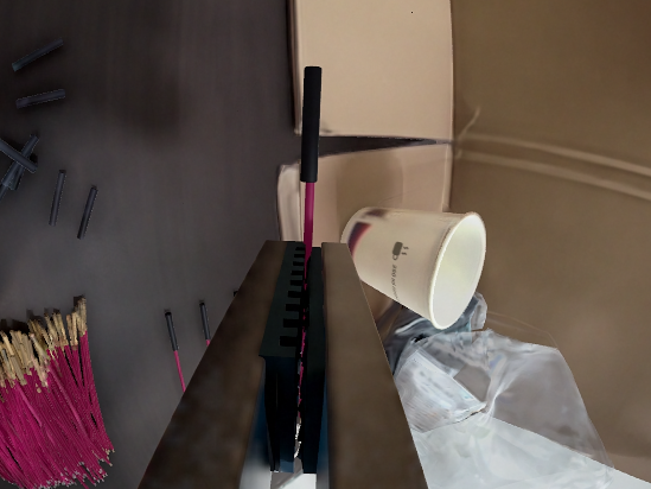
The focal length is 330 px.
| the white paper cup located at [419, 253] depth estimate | 183 millimetres |
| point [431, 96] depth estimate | 260 millimetres |
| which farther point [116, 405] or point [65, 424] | point [116, 405] |
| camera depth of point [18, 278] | 99 millimetres |
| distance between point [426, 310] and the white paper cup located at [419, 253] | 34 millimetres |
